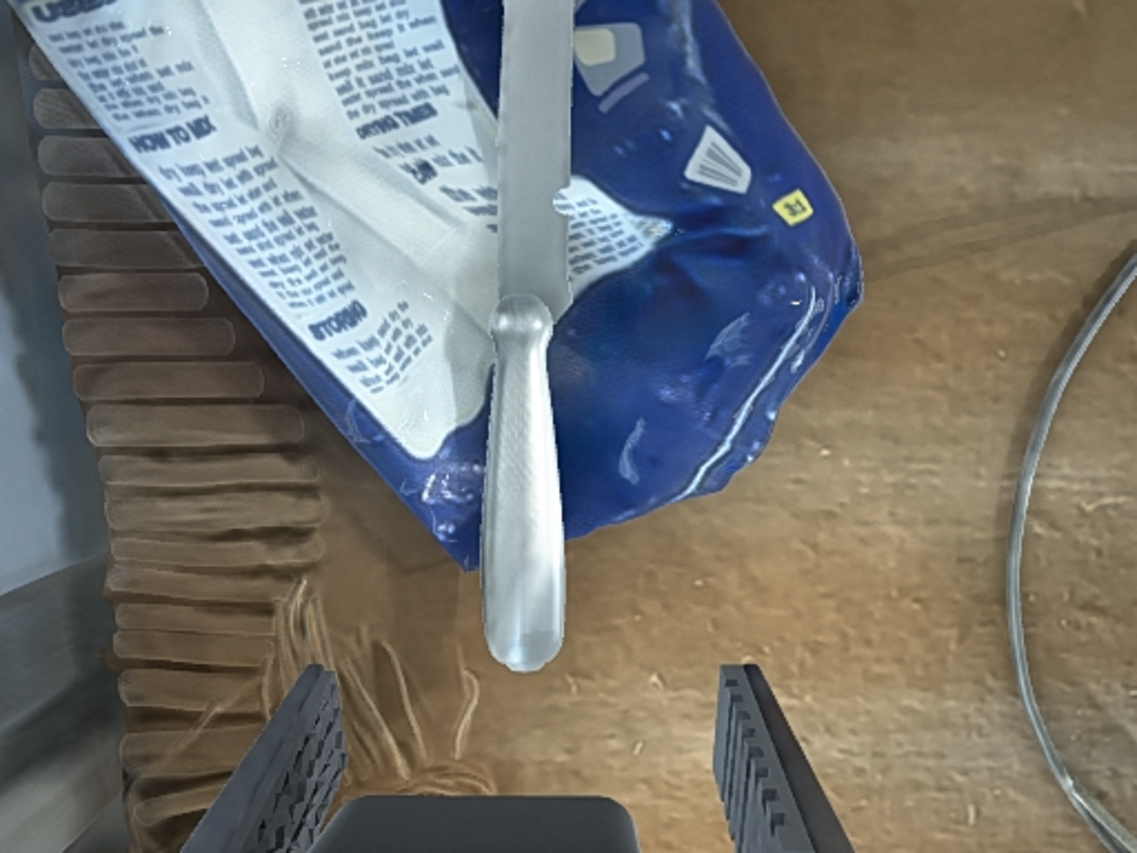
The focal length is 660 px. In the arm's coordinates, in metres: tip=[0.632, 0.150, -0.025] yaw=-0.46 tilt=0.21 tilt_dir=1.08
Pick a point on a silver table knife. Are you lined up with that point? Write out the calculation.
Silver table knife: at (525, 132)
Spot straight below the gripper: (541, 619)
Error right in the picture ≈ -0.004 m
Error up in the picture ≈ 0.128 m
Picture right, in the arm's axes = (cos(yaw), sin(yaw)) = (cos(-0.46), sin(-0.46)) = (0.896, -0.444)
Picture up, in the arm's axes = (-sin(yaw), cos(yaw)) = (0.444, 0.896)
Move = error right · picture right + error up · picture up = -0.004 · (0.896, -0.444) + 0.128 · (0.444, 0.896) = (0.053, 0.116) m
Goal = tip + move = (0.632, 0.150) + (0.053, 0.116) = (0.685, 0.266) m
Length of the move = √(0.053² + 0.116²) = 0.128 m
Lined up (within 0.02 m)? 0.128 ≥ 0.02, so no
